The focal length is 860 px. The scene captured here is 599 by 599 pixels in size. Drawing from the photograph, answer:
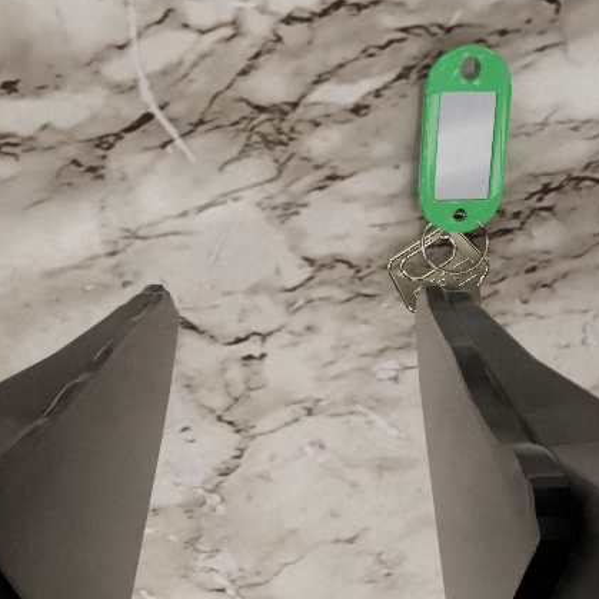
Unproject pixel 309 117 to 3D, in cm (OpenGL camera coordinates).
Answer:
(0.3, 4.6, -21.3)

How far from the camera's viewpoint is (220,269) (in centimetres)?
23.3

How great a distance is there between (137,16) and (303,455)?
0.136 m

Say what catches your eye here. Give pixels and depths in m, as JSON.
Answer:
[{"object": "green key tag", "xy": [471, 129], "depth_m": 0.212}]

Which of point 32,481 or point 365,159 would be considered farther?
point 365,159

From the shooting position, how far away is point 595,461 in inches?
3.11

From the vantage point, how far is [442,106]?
8.22 inches

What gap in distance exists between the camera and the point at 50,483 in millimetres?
93

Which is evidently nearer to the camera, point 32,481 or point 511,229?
point 32,481

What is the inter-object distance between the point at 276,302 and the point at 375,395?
42mm

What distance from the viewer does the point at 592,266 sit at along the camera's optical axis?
23.6 cm

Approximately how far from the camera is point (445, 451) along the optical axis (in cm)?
12.4

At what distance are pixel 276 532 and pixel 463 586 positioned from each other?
168 mm

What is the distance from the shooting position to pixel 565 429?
0.089m

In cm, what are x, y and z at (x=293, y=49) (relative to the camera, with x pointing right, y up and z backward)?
(-0.1, 6.2, -20.5)

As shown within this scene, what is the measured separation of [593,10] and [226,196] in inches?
4.09

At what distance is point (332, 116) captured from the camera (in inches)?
8.39
